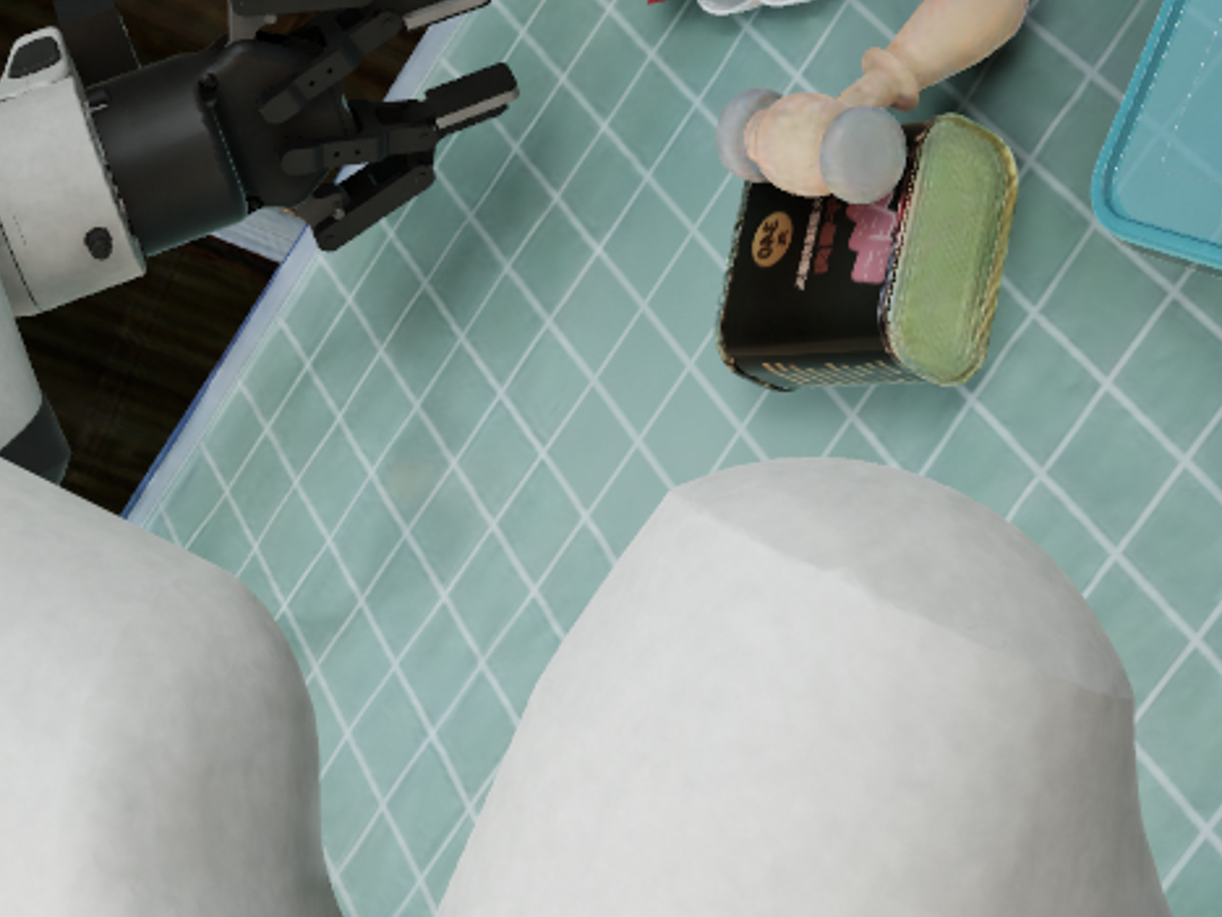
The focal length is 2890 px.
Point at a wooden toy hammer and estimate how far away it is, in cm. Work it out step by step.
Position in the image: (800, 131)
Edges: (748, 180), (1018, 30)
Apparent span = sqrt((1018 - 748)^2 + (180 - 30)^2) = 309 px
Actual span: about 11.6 cm
Depth = focal length * actual span / apparent span = 2890 * 11.6 / 309 = 108.5 cm
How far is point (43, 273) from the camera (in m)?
1.171
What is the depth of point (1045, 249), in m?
1.038
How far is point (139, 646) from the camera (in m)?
0.545
